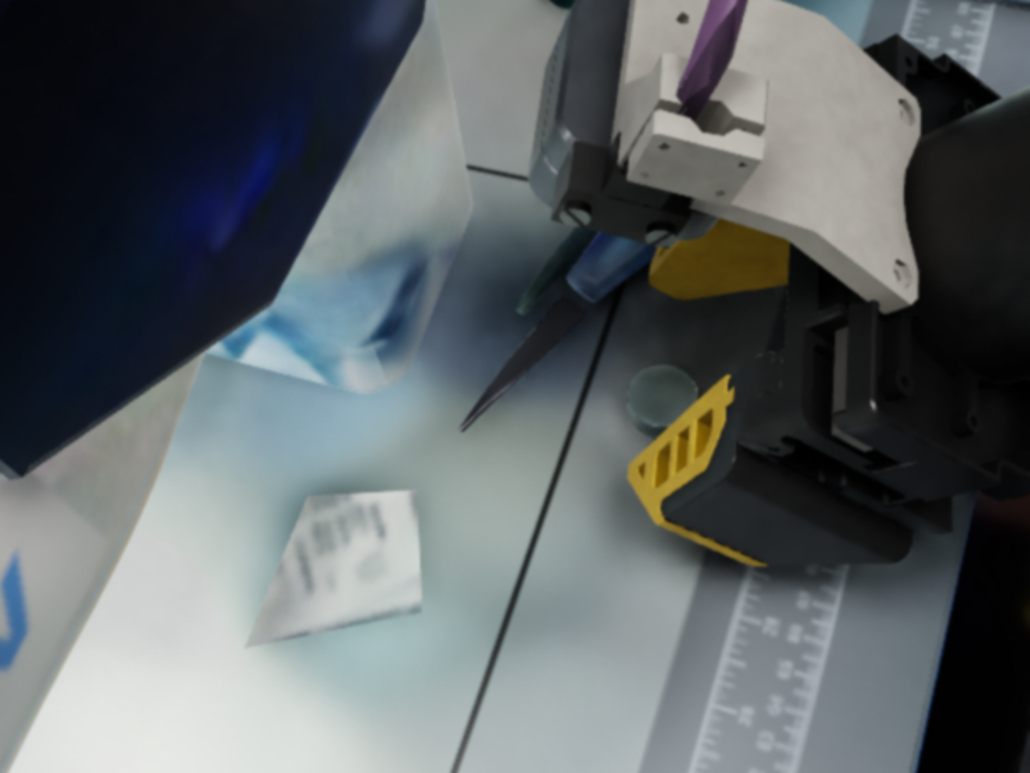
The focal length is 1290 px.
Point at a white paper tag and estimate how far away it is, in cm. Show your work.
Position in the image: (372, 565)
Edge pixels: (325, 495), (334, 629)
Span in the image = sqrt((334 - 325)^2 + (629 - 495)^2) = 134 px
Physical span ≈ 4.1 cm
Depth = focal length * physical span / span in the image = 1290 * 4.1 / 134 = 39.5 cm
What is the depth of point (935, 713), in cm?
53.9
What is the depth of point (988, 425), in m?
0.277
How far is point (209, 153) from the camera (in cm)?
20.0
